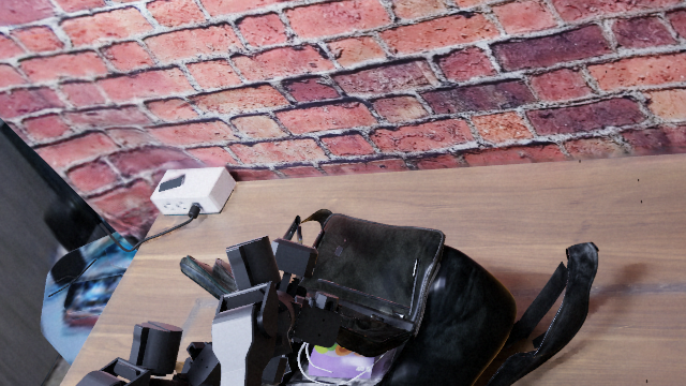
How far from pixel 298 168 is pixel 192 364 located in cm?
74.3

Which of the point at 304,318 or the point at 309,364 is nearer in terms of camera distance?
the point at 304,318

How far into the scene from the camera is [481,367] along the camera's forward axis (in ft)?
9.66

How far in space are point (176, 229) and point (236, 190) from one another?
0.13 metres

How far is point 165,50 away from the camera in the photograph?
11.098 feet

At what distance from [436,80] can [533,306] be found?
0.42 meters

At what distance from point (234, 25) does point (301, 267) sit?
672 millimetres

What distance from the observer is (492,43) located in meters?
3.09

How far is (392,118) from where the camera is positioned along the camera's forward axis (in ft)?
10.89

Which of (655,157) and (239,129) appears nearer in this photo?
(655,157)

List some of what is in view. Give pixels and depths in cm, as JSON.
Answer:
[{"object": "white power outlet box", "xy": [177, 198], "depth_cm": 363.0}]

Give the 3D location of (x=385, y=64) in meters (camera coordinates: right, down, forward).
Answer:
(0.065, -0.197, 3.214)

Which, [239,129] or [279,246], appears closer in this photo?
[279,246]

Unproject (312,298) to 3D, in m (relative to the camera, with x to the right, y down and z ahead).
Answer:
(-0.039, 0.136, 2.695)

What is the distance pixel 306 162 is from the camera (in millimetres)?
3520

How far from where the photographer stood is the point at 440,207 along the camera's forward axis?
330.9 centimetres

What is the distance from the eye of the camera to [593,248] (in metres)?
2.94

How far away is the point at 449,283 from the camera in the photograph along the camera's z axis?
2934 mm
